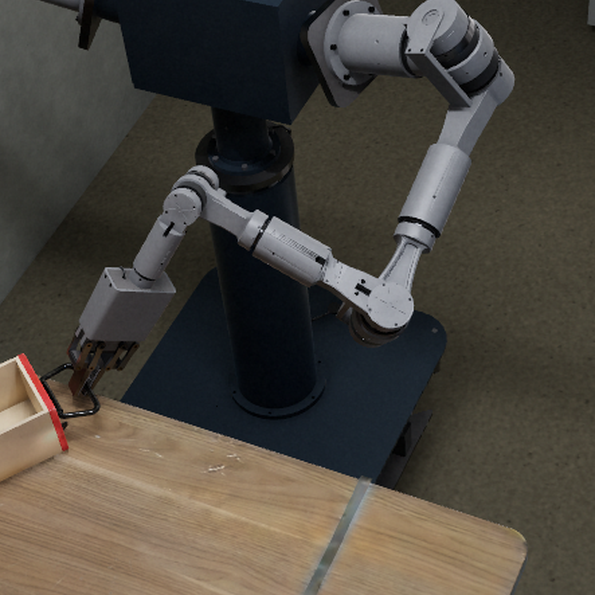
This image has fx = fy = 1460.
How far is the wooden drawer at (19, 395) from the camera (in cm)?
197.0
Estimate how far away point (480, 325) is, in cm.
315.1
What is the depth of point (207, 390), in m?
2.82
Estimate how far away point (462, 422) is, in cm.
298.6
